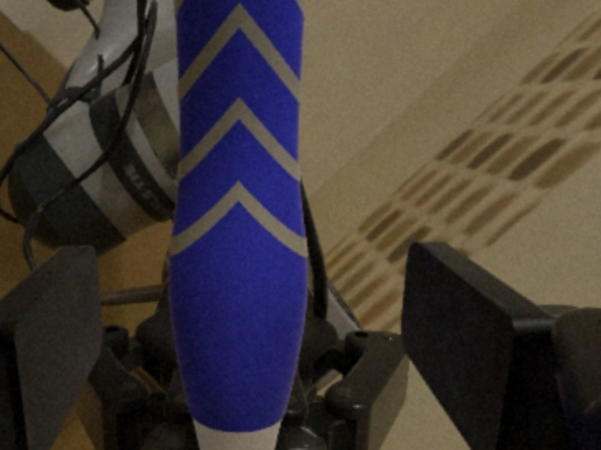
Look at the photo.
| proximity winner the spot at pixel (258, 386) vs the spot at pixel (223, 35) | spot at pixel (223, 35) |
| depth at the spot at pixel (547, 389) (centimeters) | 6.0 |
| camera depth of the spot at pixel (494, 320) (centimeters) | 6.9 |
| the spot at pixel (80, 236) distance to camera (centimeters) | 33.0 |
| farther from viewpoint the spot at pixel (530, 310) vs the spot at pixel (243, 337) | spot at pixel (243, 337) |
| point-to-point distance the spot at pixel (258, 386)–the spot at pixel (494, 320) (centimeters) | 5.4 |
